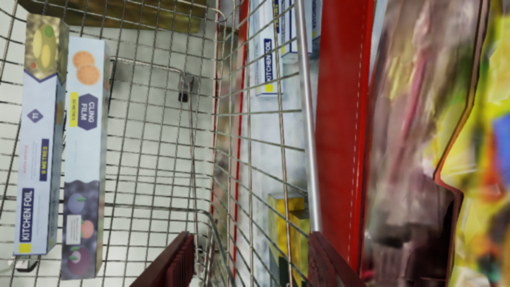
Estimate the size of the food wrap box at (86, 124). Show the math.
Real size ≈ 32.6 cm
Opposite edges: (81, 278), (90, 38)
Size in the image = √((90 - 81)² + (278 - 38)²) = 240 px
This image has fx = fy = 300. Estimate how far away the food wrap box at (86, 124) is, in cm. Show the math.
Distance = focal length · real size / size in the image = 300 · 32.6 / 240 = 40.8 cm
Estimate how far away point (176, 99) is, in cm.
85.6
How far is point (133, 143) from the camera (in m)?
0.830
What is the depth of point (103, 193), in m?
0.445
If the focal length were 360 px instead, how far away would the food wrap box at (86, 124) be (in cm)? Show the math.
Distance = focal length · real size / size in the image = 360 · 32.6 / 240 = 48.9 cm
